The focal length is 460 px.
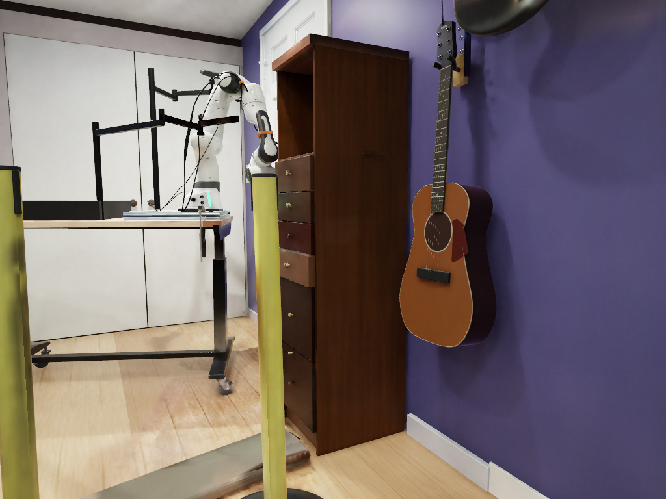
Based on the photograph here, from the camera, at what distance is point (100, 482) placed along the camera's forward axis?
152.6 cm

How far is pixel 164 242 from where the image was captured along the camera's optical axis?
3.39 m

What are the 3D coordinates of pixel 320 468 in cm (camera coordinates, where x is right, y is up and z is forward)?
(-4.2, -77.1, 160.3)

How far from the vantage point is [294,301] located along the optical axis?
5.732 ft

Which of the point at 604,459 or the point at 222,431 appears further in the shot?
the point at 222,431

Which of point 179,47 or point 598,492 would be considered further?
point 179,47

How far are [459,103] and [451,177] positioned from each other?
0.24 m

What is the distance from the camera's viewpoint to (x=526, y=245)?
130.2 cm

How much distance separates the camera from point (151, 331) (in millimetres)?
3319

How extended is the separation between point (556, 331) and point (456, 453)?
2.034ft

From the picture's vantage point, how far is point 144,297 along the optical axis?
11.005ft

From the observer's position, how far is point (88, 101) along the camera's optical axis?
10.088ft

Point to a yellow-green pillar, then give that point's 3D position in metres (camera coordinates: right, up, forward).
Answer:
[263,253], at (-0.179, -0.009, 1.164)

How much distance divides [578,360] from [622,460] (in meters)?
0.24

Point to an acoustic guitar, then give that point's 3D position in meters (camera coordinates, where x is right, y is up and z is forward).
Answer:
[430,305], at (0.307, -0.178, 1.440)

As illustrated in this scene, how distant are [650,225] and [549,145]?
33.1 cm

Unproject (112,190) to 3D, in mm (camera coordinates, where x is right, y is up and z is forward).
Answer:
(-1548, 417, 3191)

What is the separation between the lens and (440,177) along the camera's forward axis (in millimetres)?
1397

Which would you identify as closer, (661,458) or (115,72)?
(661,458)
